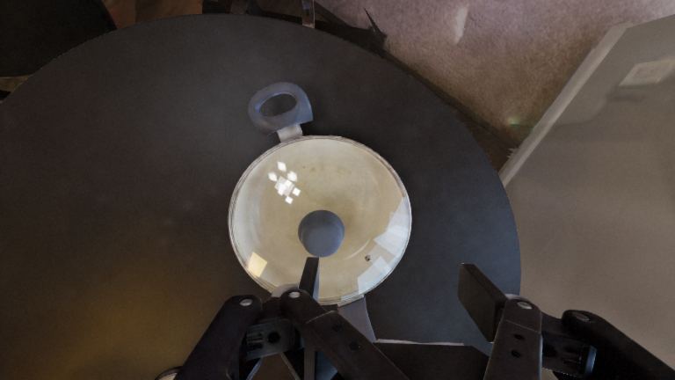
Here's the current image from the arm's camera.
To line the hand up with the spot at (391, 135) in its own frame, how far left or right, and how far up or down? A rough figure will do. right 5 centimetres, up 8 centimetres
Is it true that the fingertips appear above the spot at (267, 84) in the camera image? no
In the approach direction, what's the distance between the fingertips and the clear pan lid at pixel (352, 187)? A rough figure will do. 21 centimetres
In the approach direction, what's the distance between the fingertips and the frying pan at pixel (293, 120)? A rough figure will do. 21 centimetres
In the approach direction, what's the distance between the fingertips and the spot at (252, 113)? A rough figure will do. 21 centimetres
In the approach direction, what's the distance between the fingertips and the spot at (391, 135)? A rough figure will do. 30 centimetres
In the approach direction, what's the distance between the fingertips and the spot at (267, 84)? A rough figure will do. 28 centimetres
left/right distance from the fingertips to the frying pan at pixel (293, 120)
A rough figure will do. left 9 centimetres
